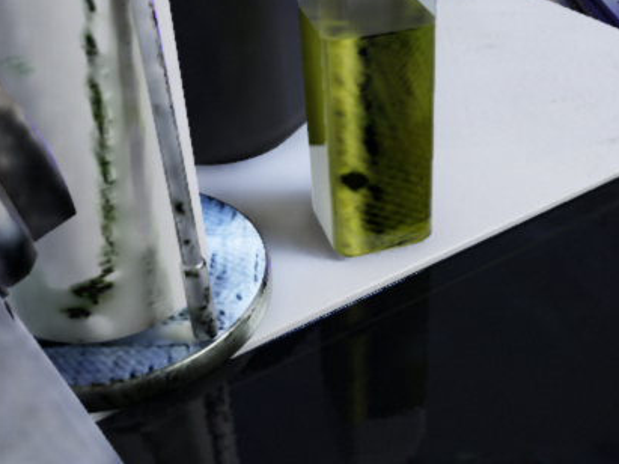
Q1. I want to know how far the olive oil bottle near 393,155 is from the paper towel holder near 125,362. Round it.
A1. around 0.17 meters

Q2. Let me know the depth of the paper towel holder near 125,362. Round it.
A2. around 0.42 meters

Q3. between the spot at pixel 592,261 and the spot at pixel 232,133 which is further from camera
A3. the spot at pixel 232,133

Q4. How far does the camera sit from the olive oil bottle near 393,155? Round it.
A4. around 0.46 meters

Q5. Could you estimate how far the spot at pixel 407,383 is from the camera? Round it.
A5. around 0.42 meters

Q6. i need the depth for the spot at pixel 213,369
Round it.
A6. around 0.43 meters

Q7. Which of the two, the spot at pixel 526,207 or the spot at pixel 148,359, is further from the camera?
A7. the spot at pixel 526,207

Q8. Give the depth of the spot at pixel 145,455 relative to the camera. Round it.
A8. around 0.39 meters

